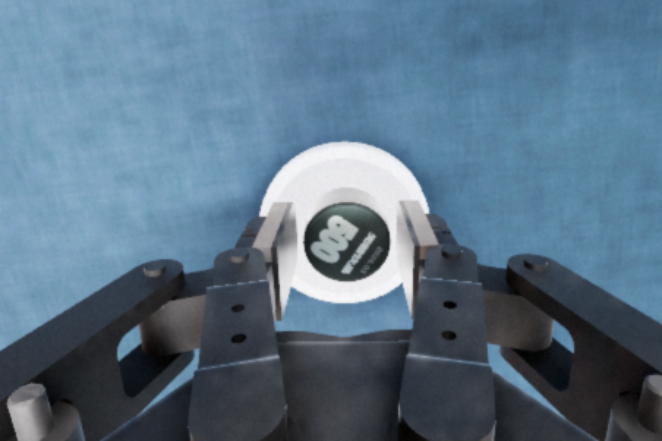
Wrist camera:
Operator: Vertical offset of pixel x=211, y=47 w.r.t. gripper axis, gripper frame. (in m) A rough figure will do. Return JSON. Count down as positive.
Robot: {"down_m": -0.06}
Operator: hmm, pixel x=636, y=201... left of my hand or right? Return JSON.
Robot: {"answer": "right"}
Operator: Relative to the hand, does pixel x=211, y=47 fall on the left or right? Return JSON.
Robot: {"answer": "left"}
